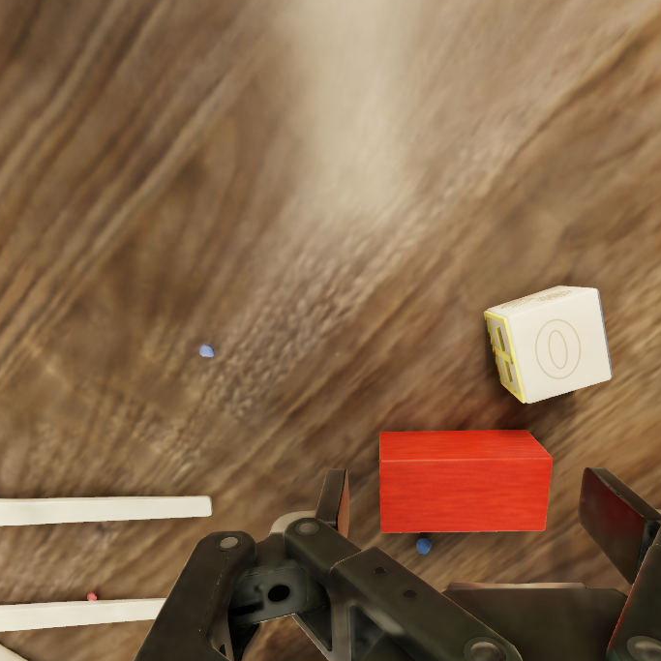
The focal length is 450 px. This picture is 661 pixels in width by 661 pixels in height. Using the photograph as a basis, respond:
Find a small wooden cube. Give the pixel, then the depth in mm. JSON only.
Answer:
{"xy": [563, 337], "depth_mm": 136}

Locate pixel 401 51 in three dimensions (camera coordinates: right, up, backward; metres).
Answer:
(0.025, 0.084, -0.163)

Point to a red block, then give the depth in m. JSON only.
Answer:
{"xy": [410, 488], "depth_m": 0.147}

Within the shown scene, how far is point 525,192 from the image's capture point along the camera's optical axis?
0.532ft

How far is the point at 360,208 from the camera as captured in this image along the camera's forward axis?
16.9cm

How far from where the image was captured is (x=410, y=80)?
0.16m

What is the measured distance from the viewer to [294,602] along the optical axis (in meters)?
0.10

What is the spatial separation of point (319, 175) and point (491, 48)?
6.6 cm

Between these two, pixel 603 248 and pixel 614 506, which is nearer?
pixel 614 506

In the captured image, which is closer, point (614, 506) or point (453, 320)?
point (614, 506)

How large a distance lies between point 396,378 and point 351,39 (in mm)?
111

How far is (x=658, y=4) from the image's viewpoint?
15.3 centimetres

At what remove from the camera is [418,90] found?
16.4cm

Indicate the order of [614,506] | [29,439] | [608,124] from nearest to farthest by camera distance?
[614,506]
[608,124]
[29,439]

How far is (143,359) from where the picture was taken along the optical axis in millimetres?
185

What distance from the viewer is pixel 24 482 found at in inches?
7.75

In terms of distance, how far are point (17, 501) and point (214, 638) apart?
0.15 metres

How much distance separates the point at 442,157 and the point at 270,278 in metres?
0.07

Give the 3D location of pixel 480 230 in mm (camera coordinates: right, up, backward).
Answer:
(56, 32, -165)
